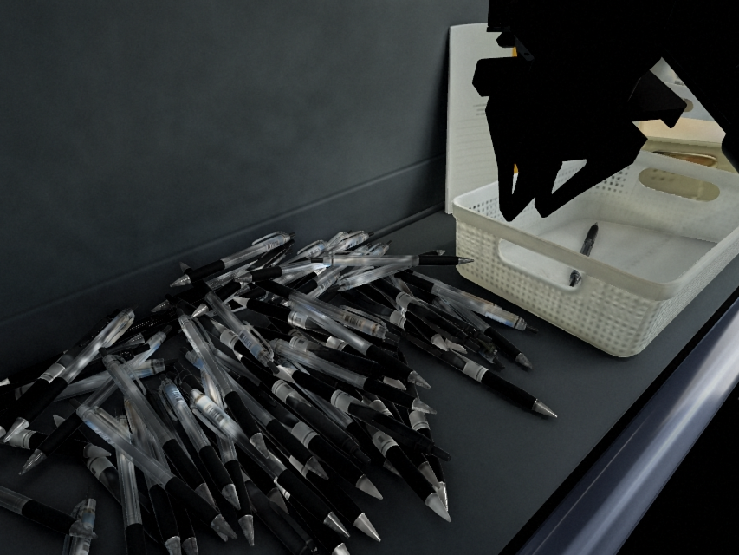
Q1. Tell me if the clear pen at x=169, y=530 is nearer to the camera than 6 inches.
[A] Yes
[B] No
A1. B

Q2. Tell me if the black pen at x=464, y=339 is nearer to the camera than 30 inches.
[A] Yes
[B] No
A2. A

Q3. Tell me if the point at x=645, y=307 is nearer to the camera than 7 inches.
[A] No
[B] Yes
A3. A

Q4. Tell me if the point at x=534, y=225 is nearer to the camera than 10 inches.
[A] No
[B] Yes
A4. A

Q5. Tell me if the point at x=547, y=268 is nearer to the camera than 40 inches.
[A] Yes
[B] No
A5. A

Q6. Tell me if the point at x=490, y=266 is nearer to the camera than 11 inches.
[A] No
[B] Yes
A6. A

